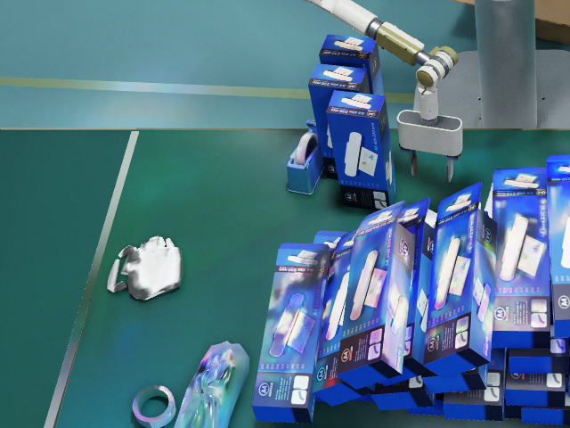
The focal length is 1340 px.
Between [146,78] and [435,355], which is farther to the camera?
[146,78]

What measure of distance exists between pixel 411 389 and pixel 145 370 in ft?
2.265

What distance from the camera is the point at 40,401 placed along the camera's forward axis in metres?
3.200

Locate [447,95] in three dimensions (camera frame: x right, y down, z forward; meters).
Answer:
(0.489, -0.355, 4.016)

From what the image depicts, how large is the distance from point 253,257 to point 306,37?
161.6cm

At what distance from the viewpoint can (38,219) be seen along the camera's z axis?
3.555m

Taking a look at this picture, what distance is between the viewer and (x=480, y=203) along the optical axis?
3339mm

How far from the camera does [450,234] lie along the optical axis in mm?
2952

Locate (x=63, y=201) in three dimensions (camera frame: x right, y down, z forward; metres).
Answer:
(-0.594, -0.035, 3.582)

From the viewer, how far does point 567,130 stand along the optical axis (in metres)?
3.458

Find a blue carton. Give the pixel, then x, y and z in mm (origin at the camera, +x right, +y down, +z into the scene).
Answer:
(368, 162), at (203, -125, 3247)

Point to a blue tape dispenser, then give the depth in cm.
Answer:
(308, 172), 340.9 cm

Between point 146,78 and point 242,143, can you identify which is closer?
point 242,143

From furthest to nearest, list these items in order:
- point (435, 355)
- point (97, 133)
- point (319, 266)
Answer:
point (97, 133)
point (319, 266)
point (435, 355)

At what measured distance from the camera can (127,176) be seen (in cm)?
359.9

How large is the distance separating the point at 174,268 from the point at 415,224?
673 millimetres

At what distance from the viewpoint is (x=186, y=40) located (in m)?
4.879

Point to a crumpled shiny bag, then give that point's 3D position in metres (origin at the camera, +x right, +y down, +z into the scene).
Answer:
(216, 400), at (-0.157, 0.429, 3.068)

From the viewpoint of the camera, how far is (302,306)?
3.084 metres

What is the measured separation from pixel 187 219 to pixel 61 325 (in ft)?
1.400
